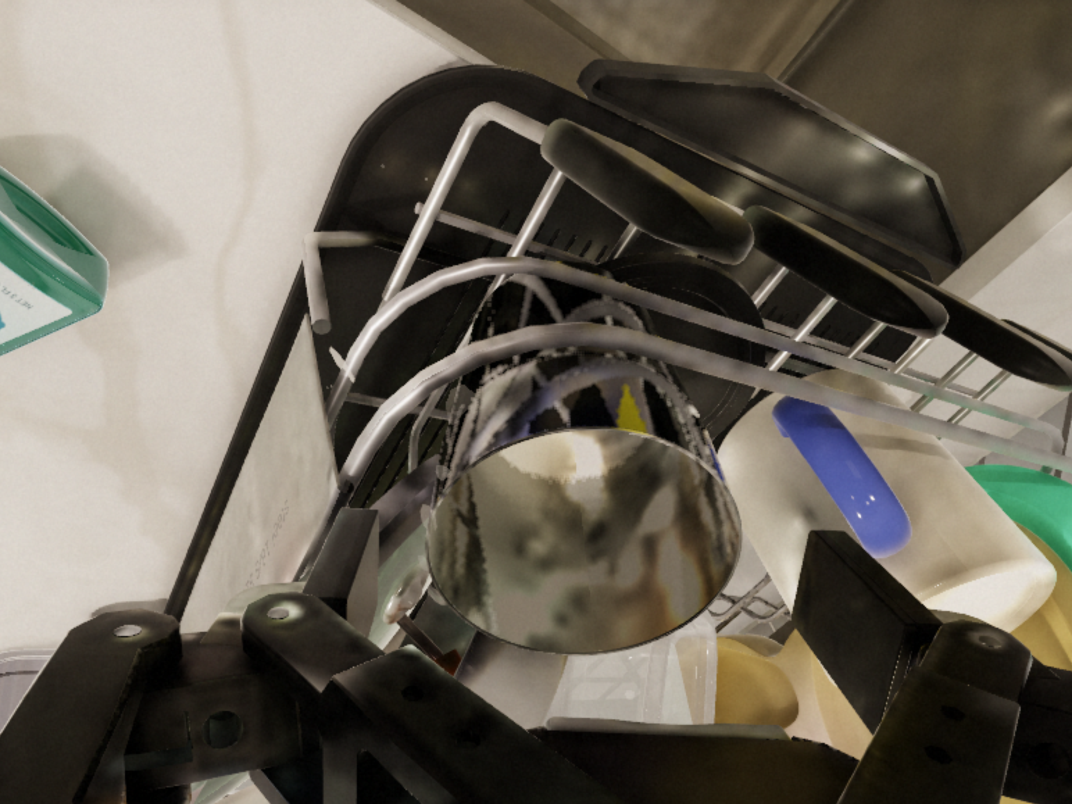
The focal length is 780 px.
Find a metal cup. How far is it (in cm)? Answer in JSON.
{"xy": [629, 474], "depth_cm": 22.4}
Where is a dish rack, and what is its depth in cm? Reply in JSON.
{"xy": [243, 551], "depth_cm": 23.5}
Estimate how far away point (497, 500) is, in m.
0.217
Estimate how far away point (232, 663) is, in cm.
10.5
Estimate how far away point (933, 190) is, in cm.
31.9
